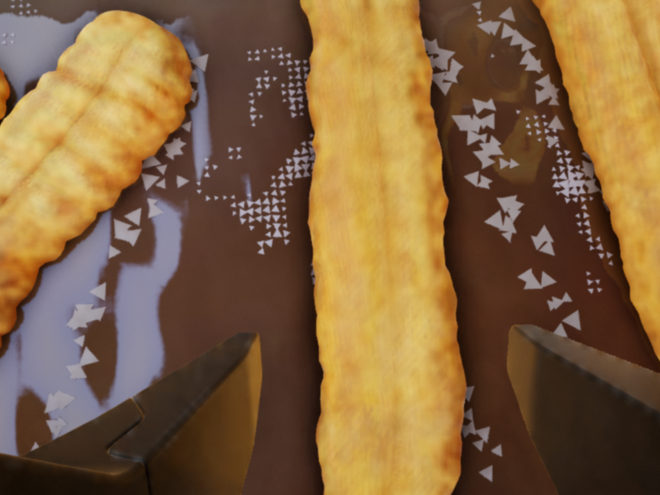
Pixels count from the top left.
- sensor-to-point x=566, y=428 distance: 8.4 cm.
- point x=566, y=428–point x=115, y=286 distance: 15.5 cm.
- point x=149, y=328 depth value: 18.7 cm.
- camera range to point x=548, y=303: 18.6 cm.
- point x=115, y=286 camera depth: 19.0 cm.
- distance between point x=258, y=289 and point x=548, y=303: 10.1 cm.
